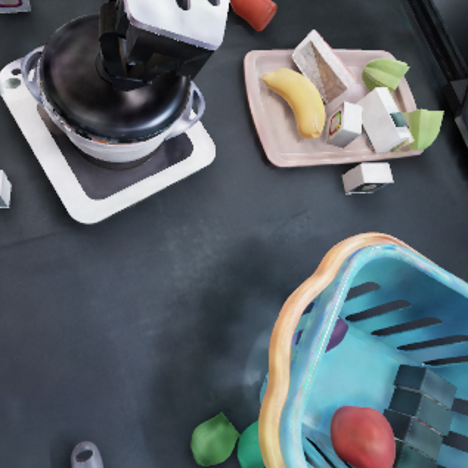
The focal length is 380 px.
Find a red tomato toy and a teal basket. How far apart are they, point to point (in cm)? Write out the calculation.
Red tomato toy: at (368, 439), depth ≈ 31.6 cm
Teal basket: at (300, 384), depth ≈ 23.6 cm
Gap in the image plane ≈ 11.3 cm
Depth gap = 31.6 - 23.6 = 8.0 cm
Distance = sqrt(gap in the image plane^2 + depth gap^2) = sqrt(11.3^2 + 8.0^2) = 13.8 cm
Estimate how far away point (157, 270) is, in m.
0.36
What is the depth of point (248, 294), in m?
0.38
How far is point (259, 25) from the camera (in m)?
0.45
